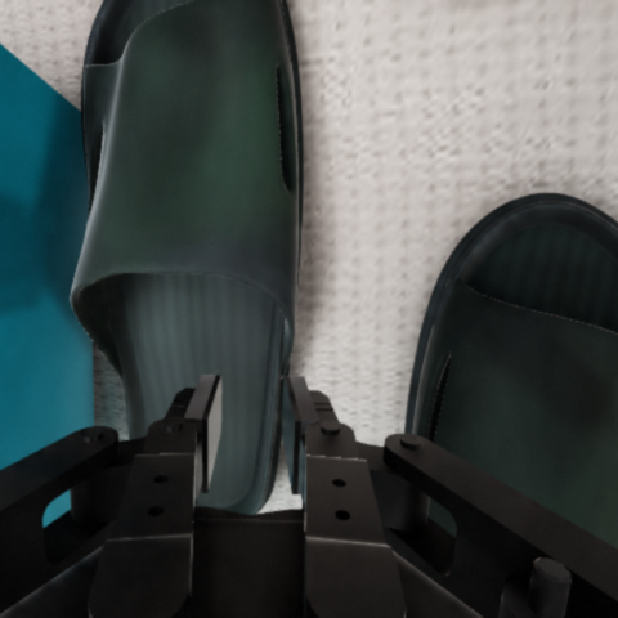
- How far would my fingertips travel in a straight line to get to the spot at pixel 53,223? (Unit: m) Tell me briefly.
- The spot at pixel 53,223 is located 0.145 metres from the end effector's fingertips.
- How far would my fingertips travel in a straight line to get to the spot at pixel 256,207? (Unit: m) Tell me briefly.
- The spot at pixel 256,207 is located 0.080 metres from the end effector's fingertips.
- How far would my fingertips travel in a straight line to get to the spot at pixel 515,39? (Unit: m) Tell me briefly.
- The spot at pixel 515,39 is located 0.201 metres from the end effector's fingertips.
